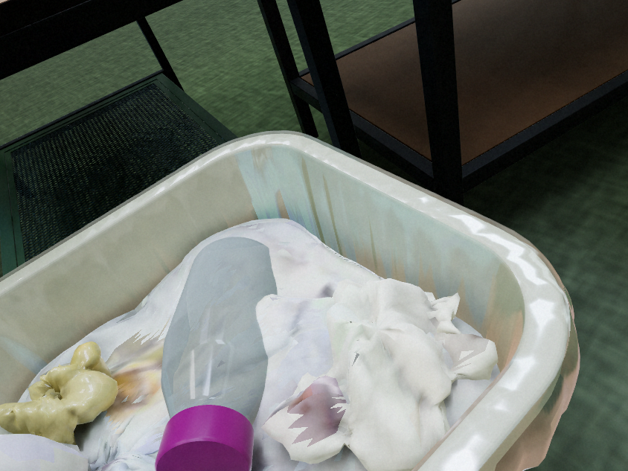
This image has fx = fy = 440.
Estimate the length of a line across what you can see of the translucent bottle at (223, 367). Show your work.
Actual size ≈ 4.7 cm
Edge pixels: (162, 359), (266, 373)
Apparent size = √((266 - 162)² + (373 - 359)²) = 105 px
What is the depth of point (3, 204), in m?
0.813
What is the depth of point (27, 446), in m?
0.156
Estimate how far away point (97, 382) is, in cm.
19.8
